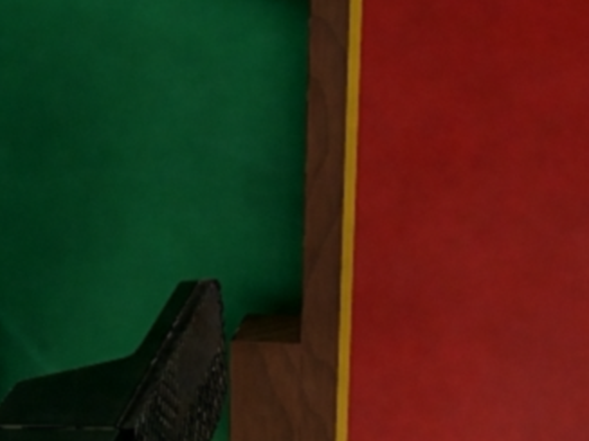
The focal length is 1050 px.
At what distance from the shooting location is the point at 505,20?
17.7 cm

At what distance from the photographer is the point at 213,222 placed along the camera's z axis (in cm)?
21.2

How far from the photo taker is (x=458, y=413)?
0.654 ft

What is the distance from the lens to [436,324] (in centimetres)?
19.5

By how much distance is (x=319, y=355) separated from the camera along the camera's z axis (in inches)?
7.89

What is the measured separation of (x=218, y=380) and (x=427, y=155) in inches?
2.21

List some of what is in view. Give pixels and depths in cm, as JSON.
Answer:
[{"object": "board", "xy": [575, 137], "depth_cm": 18.1}]

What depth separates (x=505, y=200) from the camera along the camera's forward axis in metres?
0.19

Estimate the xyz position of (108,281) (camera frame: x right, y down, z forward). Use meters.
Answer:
(-0.035, 0.011, 0.219)

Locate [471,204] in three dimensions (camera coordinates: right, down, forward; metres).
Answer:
(0.032, -0.003, 0.187)

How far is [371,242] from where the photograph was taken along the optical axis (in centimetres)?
19.2

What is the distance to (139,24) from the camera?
203 millimetres
